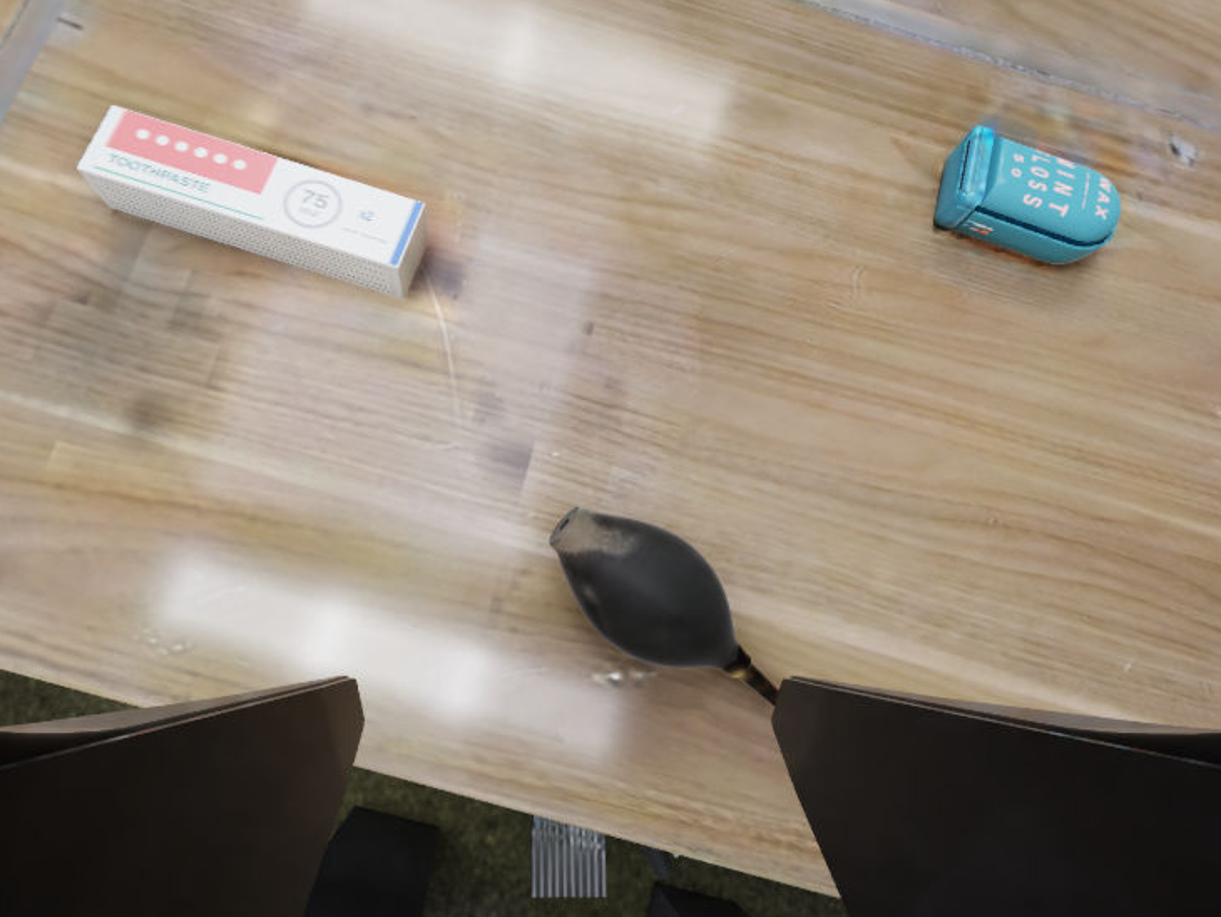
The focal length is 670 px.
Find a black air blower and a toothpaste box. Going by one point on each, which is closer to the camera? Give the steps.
Black air blower: at (679, 599), depth ≈ 25.6 cm
Toothpaste box: at (328, 216), depth ≈ 29.9 cm
Depths: 25.6 < 29.9
Answer: black air blower
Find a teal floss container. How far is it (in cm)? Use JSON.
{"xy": [1036, 220], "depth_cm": 34.0}
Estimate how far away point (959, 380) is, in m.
0.346
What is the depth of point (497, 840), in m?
1.082
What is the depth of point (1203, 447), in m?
0.352
